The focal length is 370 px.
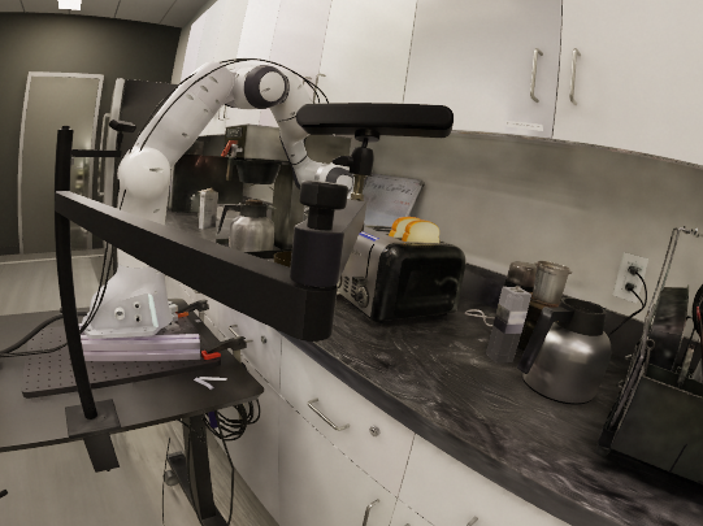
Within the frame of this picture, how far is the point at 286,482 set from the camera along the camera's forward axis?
90.4cm

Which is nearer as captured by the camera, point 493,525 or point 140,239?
point 140,239

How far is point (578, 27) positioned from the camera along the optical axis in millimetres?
519

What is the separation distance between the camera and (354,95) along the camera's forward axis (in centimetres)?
100.6

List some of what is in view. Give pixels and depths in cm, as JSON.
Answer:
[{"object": "cutlery holder", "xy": [677, 426], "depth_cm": 29.6}, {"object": "cupboard door", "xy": [360, 511], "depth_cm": 66.4}, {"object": "white drawer", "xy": [376, 444], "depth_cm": 61.1}]

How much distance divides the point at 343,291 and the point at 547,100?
65.4cm

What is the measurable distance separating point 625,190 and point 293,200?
1043 mm

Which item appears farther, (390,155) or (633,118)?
(390,155)

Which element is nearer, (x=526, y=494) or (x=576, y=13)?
(x=526, y=494)

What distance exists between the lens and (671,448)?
299 millimetres

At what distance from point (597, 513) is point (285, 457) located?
2.541 feet

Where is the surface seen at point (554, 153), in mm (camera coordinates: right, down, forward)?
(547, -299, 883)

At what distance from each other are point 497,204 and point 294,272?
3.256 ft

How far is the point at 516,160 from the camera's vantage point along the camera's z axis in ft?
3.193

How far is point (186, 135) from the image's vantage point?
0.711 meters

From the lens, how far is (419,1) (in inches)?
31.39

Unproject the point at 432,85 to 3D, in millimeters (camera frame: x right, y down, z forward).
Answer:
(185, -420, 800)

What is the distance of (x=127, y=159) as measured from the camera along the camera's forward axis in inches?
24.00
